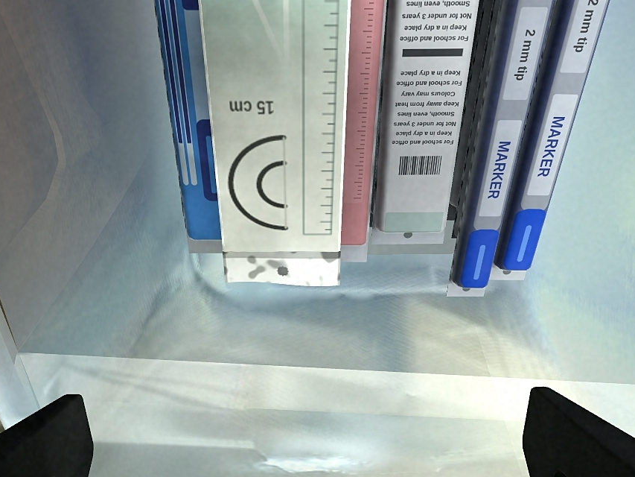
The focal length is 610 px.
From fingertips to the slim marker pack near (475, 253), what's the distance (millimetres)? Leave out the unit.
263

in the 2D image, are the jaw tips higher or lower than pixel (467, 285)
lower

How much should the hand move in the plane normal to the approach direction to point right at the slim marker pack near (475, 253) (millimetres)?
97 right, 85 down

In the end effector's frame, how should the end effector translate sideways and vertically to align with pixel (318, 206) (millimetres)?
5 right, 43 down

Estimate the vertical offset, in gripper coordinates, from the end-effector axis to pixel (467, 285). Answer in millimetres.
109 down

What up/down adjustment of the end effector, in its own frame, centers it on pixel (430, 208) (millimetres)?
53 down

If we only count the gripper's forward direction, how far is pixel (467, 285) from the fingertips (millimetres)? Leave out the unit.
234

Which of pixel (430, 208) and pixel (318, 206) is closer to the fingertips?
pixel (318, 206)

